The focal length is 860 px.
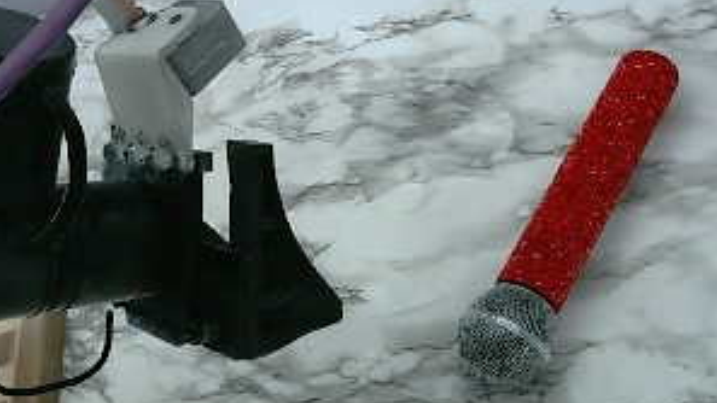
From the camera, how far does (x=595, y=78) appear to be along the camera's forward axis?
2.017 feet

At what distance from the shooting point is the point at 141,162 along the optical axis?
0.408m

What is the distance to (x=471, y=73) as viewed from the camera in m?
0.660

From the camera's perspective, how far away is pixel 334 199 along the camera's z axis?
2.102 feet

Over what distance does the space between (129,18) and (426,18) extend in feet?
1.175

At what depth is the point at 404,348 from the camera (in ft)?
1.798

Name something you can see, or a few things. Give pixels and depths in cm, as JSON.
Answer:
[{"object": "red microphone", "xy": [522, 314], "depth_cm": 47.9}]

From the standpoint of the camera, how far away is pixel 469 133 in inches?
24.73

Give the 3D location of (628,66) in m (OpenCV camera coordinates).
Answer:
(0.167, -0.083, 0.560)

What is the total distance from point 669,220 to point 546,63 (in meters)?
0.161

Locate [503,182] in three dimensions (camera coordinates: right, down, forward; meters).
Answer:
(0.097, -0.012, 0.593)

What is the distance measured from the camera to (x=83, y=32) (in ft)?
2.945

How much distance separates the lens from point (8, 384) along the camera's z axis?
2.043 ft

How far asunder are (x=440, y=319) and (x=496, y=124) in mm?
155
